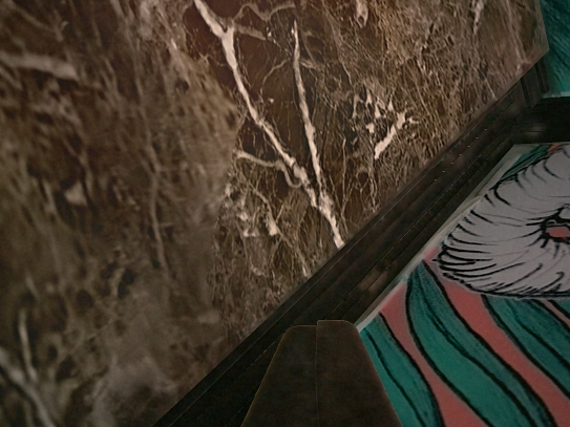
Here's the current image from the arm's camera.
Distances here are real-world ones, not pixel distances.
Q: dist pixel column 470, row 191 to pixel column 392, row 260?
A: 109 millimeters
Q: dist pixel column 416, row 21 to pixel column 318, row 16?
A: 90 millimeters
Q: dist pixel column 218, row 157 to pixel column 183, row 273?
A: 54 millimeters
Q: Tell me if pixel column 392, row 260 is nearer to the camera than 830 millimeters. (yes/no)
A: yes
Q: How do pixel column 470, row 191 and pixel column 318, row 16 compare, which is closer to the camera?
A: pixel column 318, row 16
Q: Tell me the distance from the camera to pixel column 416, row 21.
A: 449 millimeters
